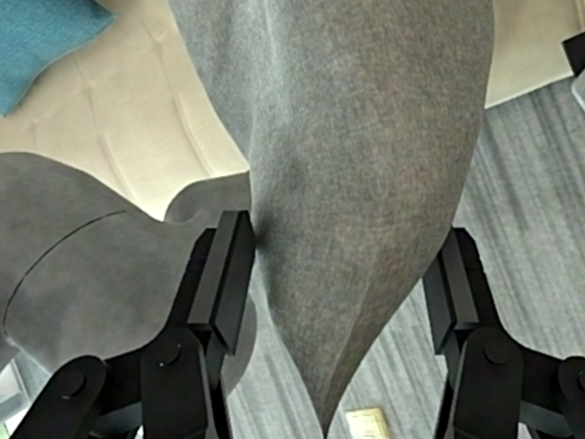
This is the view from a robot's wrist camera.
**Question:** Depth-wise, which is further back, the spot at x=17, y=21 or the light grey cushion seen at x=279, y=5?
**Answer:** spot at x=17, y=21

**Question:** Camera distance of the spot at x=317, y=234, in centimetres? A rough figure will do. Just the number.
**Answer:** 9

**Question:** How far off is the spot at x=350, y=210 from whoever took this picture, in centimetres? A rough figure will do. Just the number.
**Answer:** 9

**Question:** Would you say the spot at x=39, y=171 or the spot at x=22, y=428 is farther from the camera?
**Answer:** spot at x=39, y=171

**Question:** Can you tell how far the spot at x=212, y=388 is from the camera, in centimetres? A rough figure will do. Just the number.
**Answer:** 10

